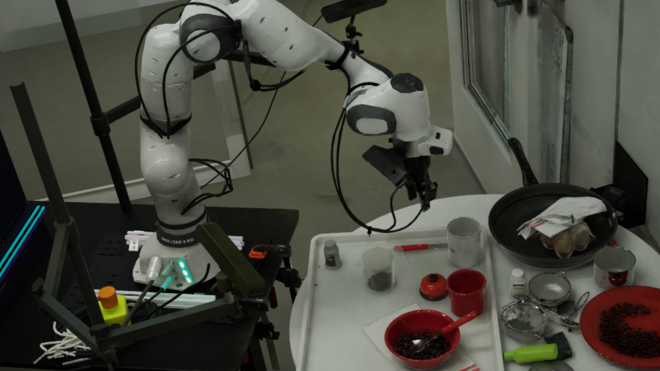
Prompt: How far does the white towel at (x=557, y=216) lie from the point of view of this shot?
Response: around 2.44 m

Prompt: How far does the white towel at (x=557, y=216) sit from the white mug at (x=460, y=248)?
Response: around 0.25 m

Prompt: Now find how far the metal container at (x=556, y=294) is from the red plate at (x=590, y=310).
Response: around 0.10 m

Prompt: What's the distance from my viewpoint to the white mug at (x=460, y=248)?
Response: around 2.42 m

